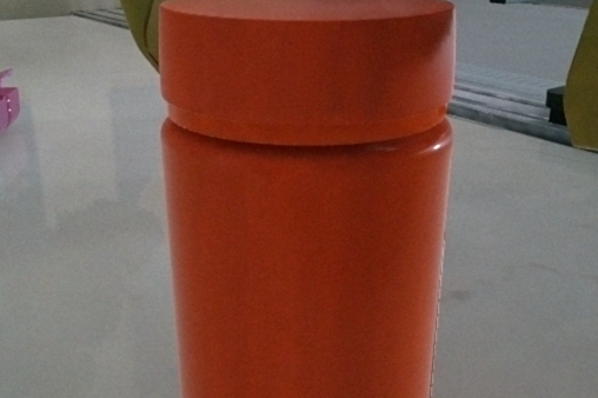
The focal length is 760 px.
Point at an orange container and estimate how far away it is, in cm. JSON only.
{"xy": [316, 94], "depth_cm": 11.2}
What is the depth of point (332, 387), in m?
0.13
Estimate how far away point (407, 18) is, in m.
0.11
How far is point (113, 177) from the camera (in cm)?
40.5
